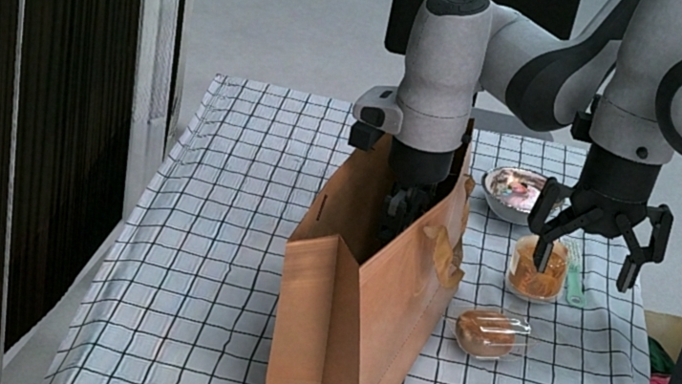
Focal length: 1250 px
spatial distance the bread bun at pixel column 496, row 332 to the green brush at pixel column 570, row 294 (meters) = 0.22
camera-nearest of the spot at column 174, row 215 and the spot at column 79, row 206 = spot at column 174, row 215
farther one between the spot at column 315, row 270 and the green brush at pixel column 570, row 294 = green brush at pixel column 570, row 294
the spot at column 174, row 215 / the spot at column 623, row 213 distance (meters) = 0.74
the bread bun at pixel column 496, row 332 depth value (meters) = 1.65
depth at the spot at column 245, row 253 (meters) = 1.78
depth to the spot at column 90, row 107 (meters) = 2.28
